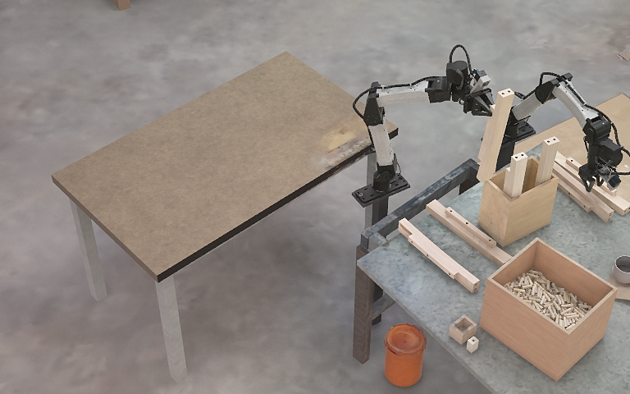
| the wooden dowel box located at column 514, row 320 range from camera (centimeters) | 334 |
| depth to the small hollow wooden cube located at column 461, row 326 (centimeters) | 349 |
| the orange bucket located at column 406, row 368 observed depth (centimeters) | 417 |
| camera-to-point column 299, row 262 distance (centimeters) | 474 |
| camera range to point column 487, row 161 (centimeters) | 356 |
